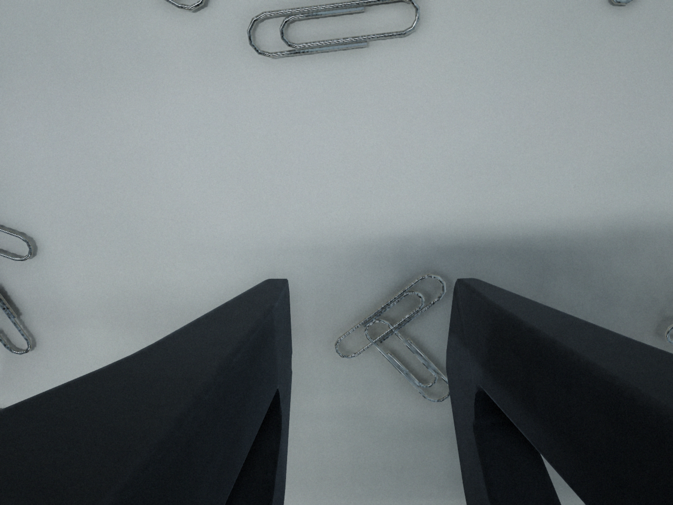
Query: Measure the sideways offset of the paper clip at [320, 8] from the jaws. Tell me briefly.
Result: About 0.7 centimeters left, I think.
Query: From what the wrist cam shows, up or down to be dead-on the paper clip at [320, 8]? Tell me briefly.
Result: Up in the wrist-cam view.
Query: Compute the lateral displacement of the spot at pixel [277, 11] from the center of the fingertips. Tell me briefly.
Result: 1.4 centimeters left or so.
